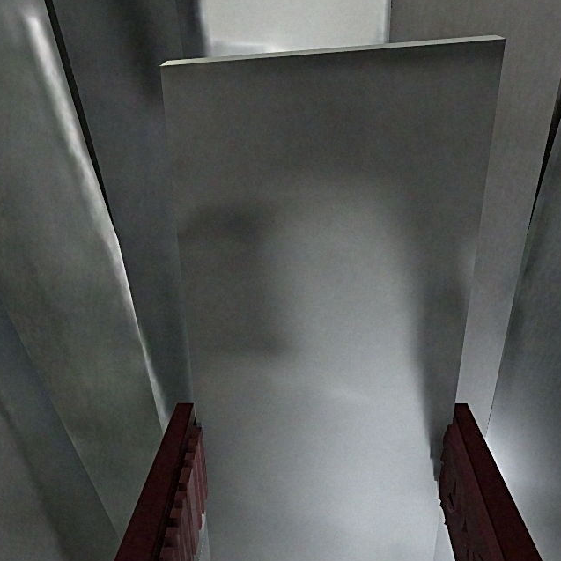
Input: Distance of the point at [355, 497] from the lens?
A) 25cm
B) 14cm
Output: B
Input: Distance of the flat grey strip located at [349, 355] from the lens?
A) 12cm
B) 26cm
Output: A
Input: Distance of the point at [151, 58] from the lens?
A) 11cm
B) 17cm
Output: B
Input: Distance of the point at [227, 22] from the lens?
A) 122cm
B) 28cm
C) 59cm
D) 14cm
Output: D
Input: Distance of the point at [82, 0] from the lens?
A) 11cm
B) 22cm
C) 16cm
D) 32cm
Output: C
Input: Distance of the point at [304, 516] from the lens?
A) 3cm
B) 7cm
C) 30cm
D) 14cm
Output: D
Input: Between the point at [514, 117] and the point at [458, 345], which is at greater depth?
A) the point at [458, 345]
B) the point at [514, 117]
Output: B
